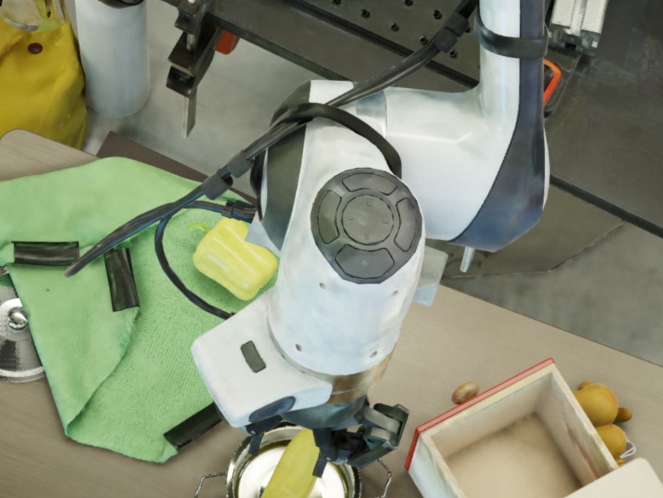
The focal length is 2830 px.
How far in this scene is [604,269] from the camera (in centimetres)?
294.0

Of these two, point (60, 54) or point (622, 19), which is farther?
point (60, 54)

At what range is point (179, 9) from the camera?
2.195m

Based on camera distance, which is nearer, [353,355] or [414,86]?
[353,355]

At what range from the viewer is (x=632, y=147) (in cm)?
222.1

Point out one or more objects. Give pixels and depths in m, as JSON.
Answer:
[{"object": "yellow pepper", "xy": [239, 273], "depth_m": 2.124}]

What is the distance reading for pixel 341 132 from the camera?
1.774 m

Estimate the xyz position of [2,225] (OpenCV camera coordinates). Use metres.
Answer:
(-0.249, -0.018, 2.149)

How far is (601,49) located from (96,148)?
848 millimetres

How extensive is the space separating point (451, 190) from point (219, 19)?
503 millimetres

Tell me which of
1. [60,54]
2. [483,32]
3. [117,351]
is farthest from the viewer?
[60,54]

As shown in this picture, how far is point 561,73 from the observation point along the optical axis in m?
2.228

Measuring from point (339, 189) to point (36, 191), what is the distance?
19.55 inches

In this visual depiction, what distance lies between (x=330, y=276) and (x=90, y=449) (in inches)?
17.71

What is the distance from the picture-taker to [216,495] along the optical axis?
2102mm

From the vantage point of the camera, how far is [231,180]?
1.800m

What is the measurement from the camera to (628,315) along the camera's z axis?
115.07 inches

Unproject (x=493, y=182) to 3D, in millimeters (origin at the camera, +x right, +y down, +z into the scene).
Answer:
(103, -42, 1793)
